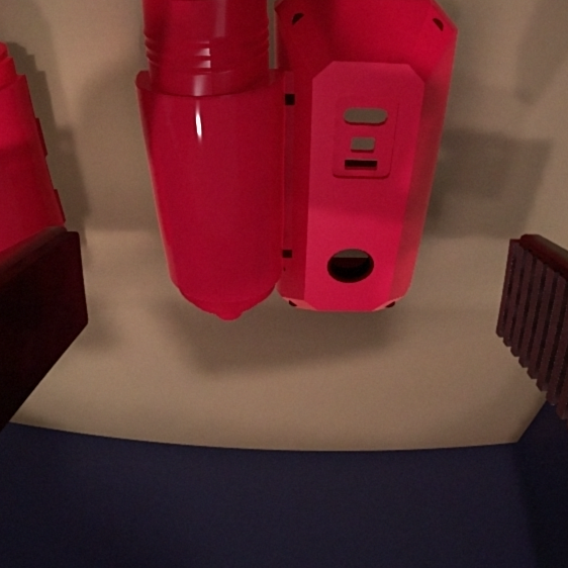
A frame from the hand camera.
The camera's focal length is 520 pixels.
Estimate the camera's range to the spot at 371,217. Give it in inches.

4.7 inches

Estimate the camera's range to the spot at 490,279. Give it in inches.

6.3 inches

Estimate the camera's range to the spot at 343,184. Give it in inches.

4.5 inches

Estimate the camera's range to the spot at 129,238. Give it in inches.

6.0 inches

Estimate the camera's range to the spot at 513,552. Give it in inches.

7.9 inches

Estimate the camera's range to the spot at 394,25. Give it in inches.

3.7 inches

